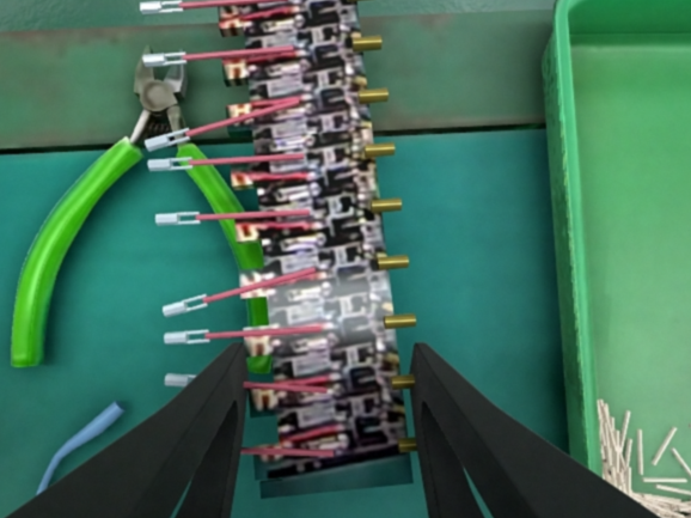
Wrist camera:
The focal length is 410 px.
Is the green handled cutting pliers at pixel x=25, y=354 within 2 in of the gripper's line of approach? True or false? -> False.
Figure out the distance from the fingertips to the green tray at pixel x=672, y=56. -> About 6.7 in from the green tray.
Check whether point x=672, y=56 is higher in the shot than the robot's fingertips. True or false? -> True.
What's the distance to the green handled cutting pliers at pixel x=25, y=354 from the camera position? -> It's 5.5 in away.
